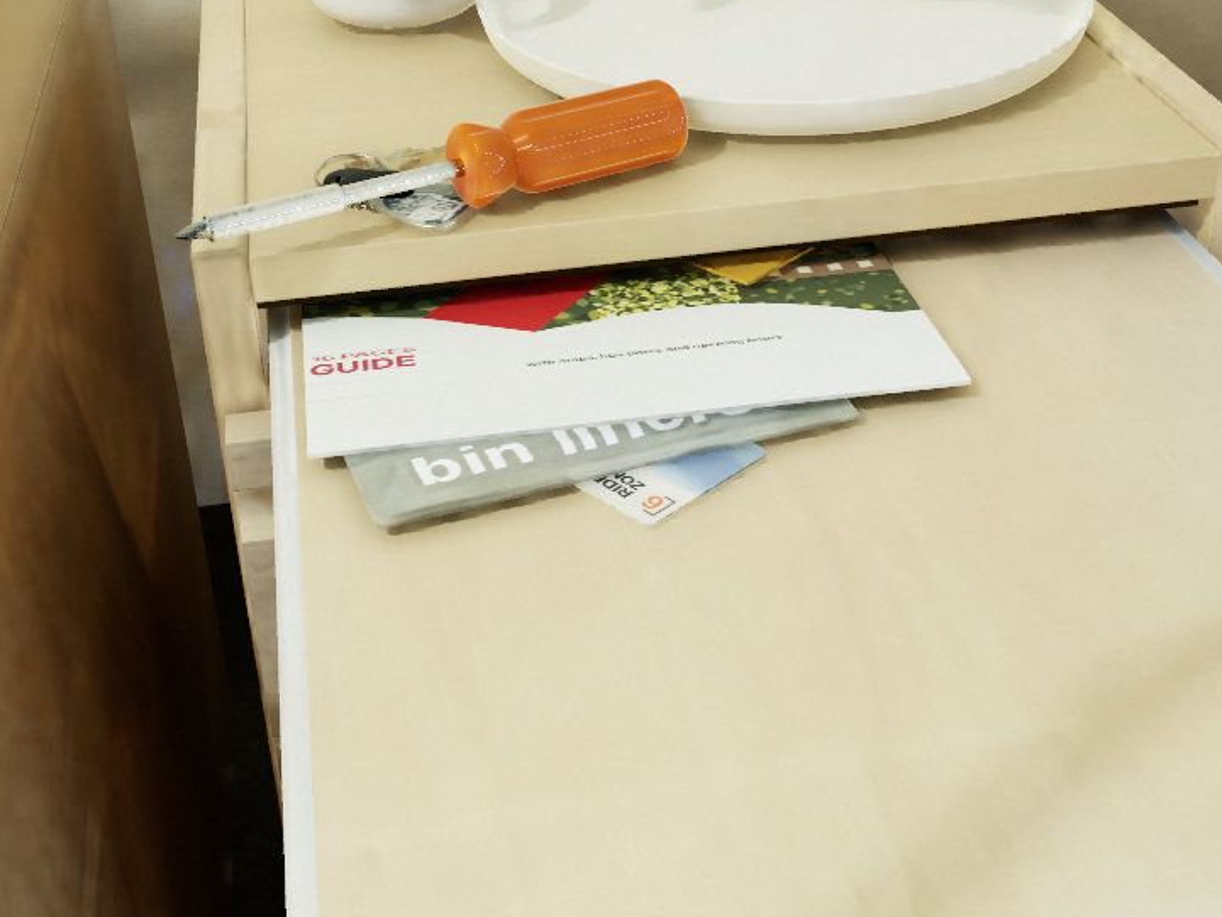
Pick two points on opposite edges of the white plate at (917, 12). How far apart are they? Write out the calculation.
Real span ≈ 26.2 cm
Opposite edges: (477, 12), (1093, 12)
Span in the image = 1093 - 477 = 616 px
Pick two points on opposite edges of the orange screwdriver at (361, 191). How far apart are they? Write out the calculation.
Real span ≈ 18.8 cm
Opposite edges: (177, 238), (686, 110)
Span in the image = √((686 - 177)² + (238 - 110)²) = 525 px
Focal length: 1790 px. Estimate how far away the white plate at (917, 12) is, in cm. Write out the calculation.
Distance = focal length · real span / span in the image = 1790 · 26.2 / 616 = 76.1 cm
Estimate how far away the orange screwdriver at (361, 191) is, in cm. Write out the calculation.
Distance = focal length · real span / span in the image = 1790 · 18.8 / 525 = 64.1 cm
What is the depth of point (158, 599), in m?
1.005
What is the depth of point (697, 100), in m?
0.665
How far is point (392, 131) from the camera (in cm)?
69.7
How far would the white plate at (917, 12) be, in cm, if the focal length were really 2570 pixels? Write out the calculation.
Distance = focal length · real span / span in the image = 2570 · 26.2 / 616 = 109.3 cm
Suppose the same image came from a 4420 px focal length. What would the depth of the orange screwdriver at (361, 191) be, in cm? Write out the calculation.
Distance = focal length · real span / span in the image = 4420 · 18.8 / 525 = 158.3 cm
